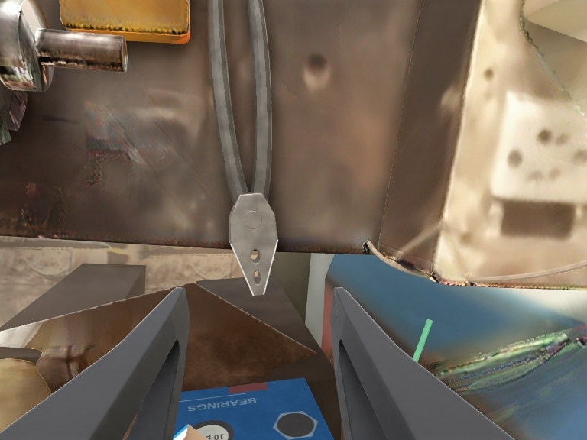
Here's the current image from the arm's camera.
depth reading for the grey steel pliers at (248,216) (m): 0.207
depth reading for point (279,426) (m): 0.421
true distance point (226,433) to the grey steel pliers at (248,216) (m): 0.308
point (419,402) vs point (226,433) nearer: point (419,402)
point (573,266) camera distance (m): 0.155
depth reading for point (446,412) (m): 0.066
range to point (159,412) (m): 0.097
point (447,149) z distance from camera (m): 0.182
